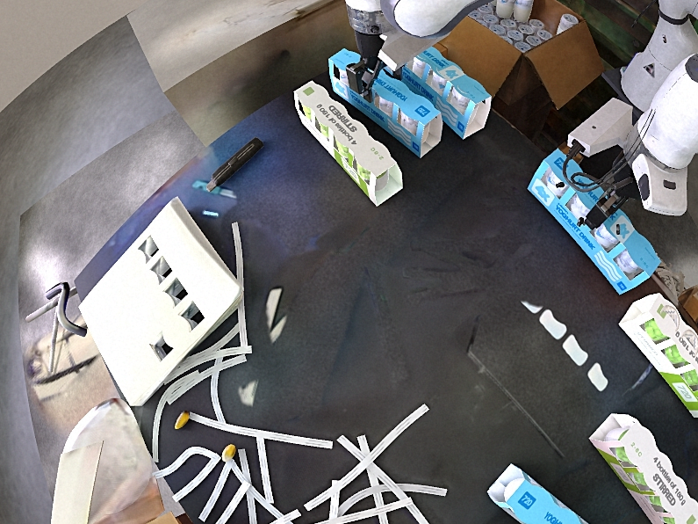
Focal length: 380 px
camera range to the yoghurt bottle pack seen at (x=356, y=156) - 63.2 centimeters.
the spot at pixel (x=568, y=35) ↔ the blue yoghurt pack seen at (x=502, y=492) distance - 110.6 centimeters.
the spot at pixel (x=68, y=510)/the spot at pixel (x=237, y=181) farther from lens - The spot at pixel (x=237, y=181).
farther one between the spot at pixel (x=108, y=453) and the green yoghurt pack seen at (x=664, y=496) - The spot at pixel (x=108, y=453).
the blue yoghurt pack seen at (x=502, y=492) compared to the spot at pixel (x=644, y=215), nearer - The blue yoghurt pack seen at (x=502, y=492).
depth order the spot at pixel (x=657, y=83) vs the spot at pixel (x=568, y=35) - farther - The spot at pixel (x=568, y=35).
